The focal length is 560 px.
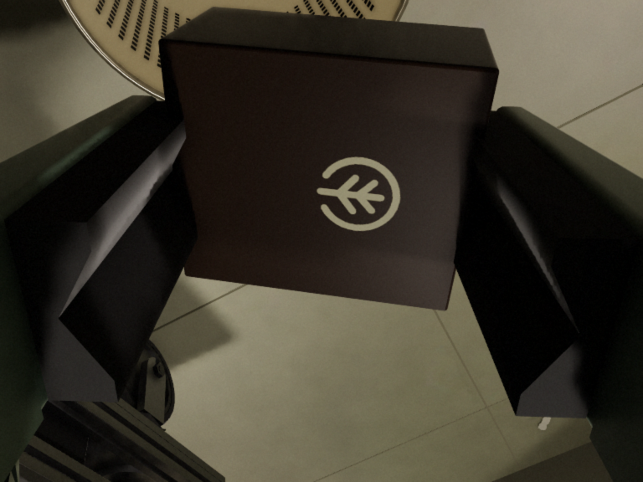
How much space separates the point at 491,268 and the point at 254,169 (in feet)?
0.125

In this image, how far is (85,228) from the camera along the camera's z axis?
0.168 ft

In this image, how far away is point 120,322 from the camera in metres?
0.065

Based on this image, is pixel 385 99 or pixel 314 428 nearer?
pixel 385 99

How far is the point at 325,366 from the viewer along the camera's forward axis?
101.3 centimetres

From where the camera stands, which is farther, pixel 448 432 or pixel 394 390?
pixel 448 432

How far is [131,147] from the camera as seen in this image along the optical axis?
7.1 cm

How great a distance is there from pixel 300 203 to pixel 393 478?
135.5 cm

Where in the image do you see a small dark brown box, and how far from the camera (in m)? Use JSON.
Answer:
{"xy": [299, 116], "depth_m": 0.082}

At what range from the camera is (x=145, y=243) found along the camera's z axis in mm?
77

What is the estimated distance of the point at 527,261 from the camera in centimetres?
7.0

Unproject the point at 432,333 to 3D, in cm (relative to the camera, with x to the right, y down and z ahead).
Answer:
(19.9, 16.6, 100.9)

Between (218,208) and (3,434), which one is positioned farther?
(218,208)

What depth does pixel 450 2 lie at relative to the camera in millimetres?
644

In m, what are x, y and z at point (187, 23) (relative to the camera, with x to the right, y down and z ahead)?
(-0.021, -0.034, 0.087)

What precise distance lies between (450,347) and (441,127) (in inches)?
39.89

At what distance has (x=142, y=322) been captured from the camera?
68 mm
